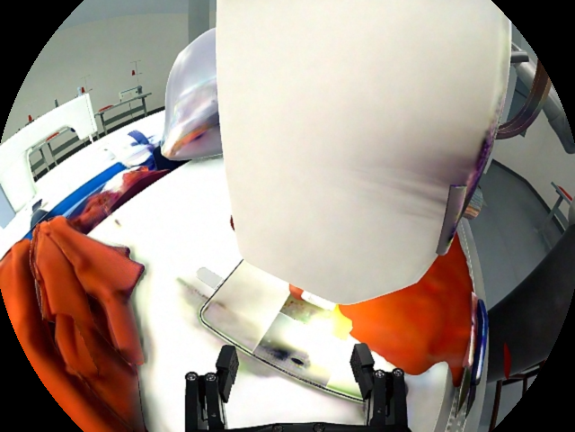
1. Should the hand be moved left or right to match up with the orange cloth near (80,263)?
left
2. Left/right offset of the sewing machine slide plate near (298,359) with respect to the end effector? Report lengths in cm.
0.4 to the right
3. how far r the fingers from the spot at pixel (89,260)
Report lengths in cm. Number only.
22.6
4. What's the remaining forward stroke to the sewing machine slide plate near (298,359)? Report lengths in cm. Number only.
2.3
5. Measure the gap from the fingertips to the spot at pixel (297,355). Report lengths in cm. Number only.
3.8
